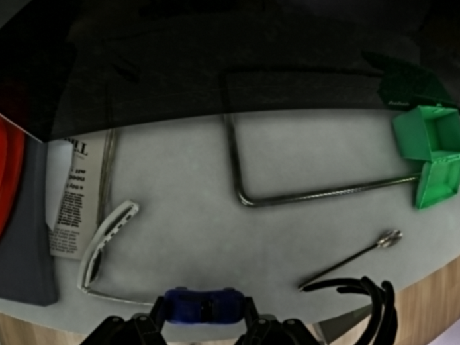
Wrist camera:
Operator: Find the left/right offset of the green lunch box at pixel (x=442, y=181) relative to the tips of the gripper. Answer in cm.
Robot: Right by 40.2 cm.
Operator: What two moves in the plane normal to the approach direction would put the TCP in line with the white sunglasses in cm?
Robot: Left by 11.8 cm, then up by 1.3 cm.
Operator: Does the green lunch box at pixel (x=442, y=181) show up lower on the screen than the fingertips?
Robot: No.
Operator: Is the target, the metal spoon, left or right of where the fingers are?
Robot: Right.
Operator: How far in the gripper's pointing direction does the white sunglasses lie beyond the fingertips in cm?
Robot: 1.3 cm.
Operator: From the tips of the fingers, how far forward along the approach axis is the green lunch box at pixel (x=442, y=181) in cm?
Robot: 7.4 cm.
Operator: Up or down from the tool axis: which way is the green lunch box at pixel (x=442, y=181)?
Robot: Up.
